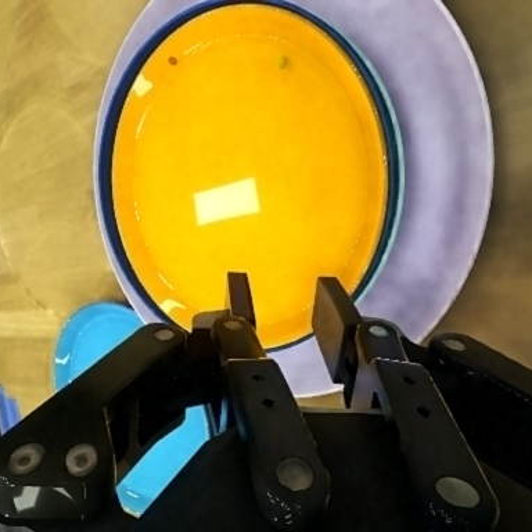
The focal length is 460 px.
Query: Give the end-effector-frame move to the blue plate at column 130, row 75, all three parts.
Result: 3 inches to the left, 3 inches up, 5 inches forward
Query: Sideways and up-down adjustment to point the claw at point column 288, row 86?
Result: 1 inch to the right, 3 inches up
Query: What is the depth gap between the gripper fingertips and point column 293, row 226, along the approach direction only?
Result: approx. 3 inches
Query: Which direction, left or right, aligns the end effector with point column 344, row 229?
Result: right
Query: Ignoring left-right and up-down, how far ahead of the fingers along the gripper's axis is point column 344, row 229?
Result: approx. 2 inches
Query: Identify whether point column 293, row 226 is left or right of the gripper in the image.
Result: right
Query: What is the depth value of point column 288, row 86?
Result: approx. 9 inches
